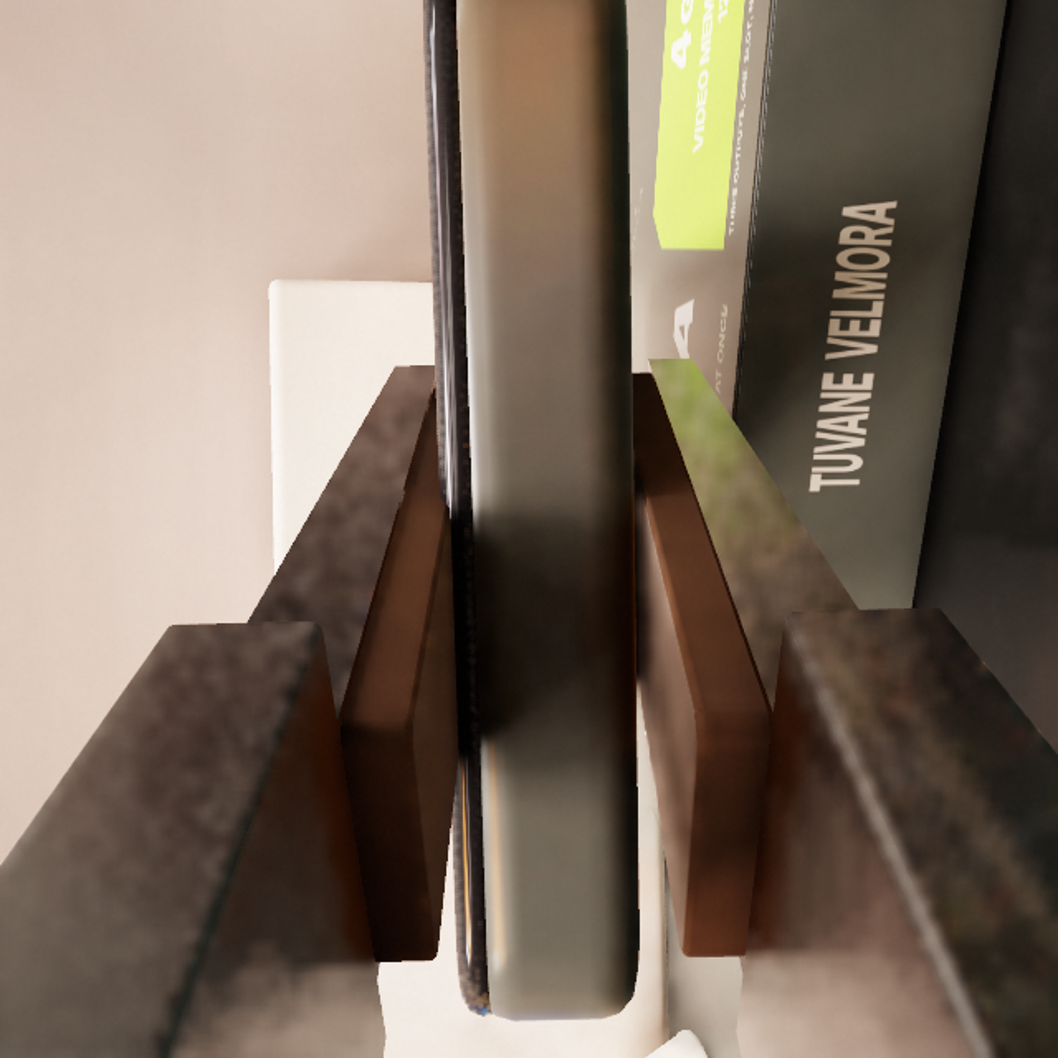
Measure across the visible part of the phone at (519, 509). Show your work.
Physical size ≈ 1.1 cm
Edges: (450, 511), (634, 508)
Size in the image = √((634 − 450)² + (511 − 508)²) = 184 px
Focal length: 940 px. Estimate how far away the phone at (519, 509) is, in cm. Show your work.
Depth = focal length × physical size / size in the image = 940 × 1.1 / 184 = 5.6 cm
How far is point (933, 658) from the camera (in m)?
0.033
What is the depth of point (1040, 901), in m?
0.024
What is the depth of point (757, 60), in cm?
16.8
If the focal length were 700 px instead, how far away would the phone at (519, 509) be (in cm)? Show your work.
Depth = focal length × physical size / size in the image = 700 × 1.1 / 184 = 4.2 cm
